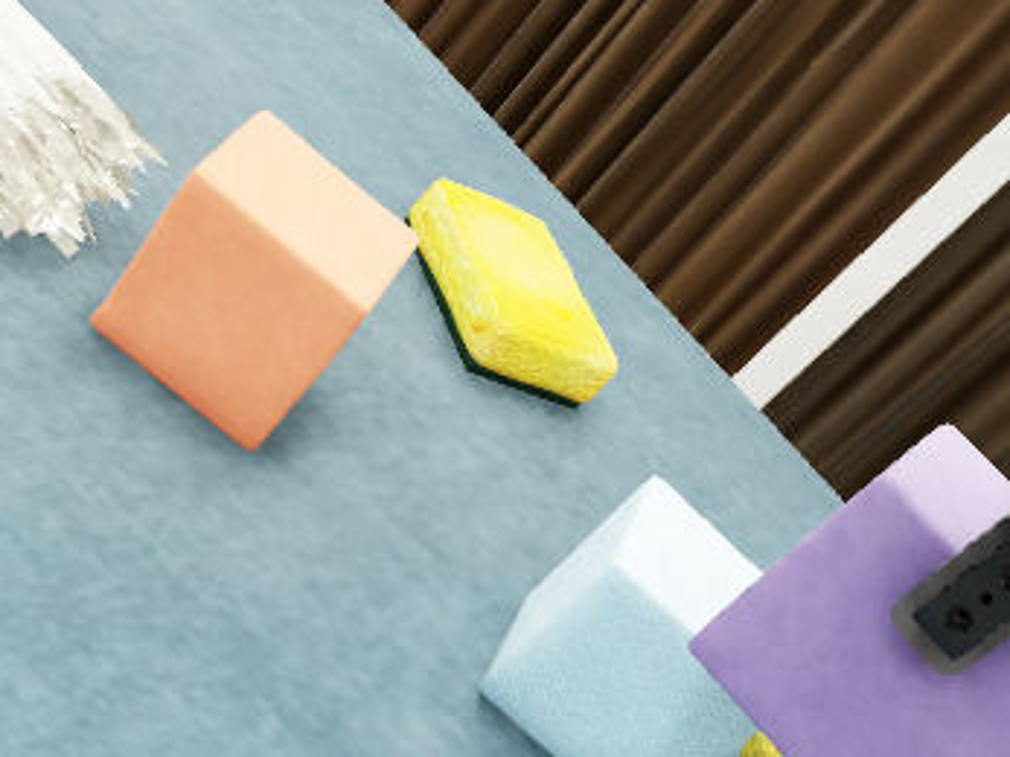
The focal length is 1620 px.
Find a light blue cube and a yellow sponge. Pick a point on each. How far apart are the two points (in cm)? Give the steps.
Light blue cube: at (635, 726), depth ≈ 52.0 cm
Yellow sponge: at (507, 312), depth ≈ 66.7 cm
Offset across the image ≈ 15.8 cm
Depth offset = 66.7 − 52.0 = 14.7 cm
Straight-line distance = √(offset across the image² + depth offset²) = √(15.8² + 14.7²) = 21.6 cm
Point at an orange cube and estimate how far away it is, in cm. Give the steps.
Pixel: (257, 263)
Opposite edges: (165, 385), (337, 172)
Size in pixels = √((337 − 165)² + (385 − 172)²) = 274 px
True size ≈ 9.4 cm
Distance from the camera = focal length × true size ÷ size in pixels = 1620 × 9.4 ÷ 274 = 55.6 cm
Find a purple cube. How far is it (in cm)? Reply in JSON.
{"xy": [860, 720], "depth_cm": 40.1}
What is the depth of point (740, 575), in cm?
54.3
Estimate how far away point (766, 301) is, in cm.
115.0
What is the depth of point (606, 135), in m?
1.188
